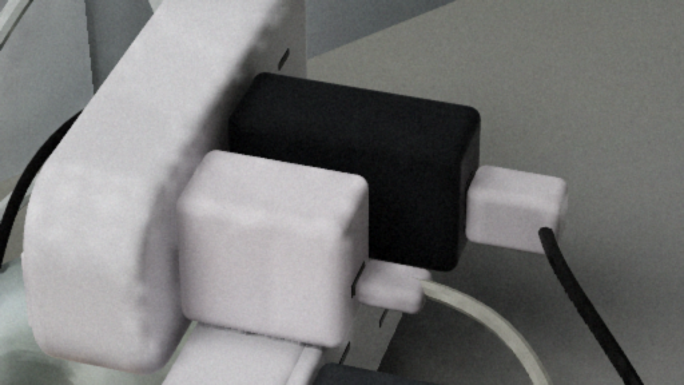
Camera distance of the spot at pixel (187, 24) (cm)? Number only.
50.1

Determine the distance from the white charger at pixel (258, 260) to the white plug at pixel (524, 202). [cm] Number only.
6.0

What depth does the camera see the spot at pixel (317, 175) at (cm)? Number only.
46.8

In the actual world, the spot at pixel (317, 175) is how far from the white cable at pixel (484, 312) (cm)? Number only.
4.5

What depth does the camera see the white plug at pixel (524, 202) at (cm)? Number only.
48.0

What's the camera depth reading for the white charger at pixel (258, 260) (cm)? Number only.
46.3

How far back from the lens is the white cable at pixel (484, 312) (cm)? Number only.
46.0

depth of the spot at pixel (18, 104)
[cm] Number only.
60.1

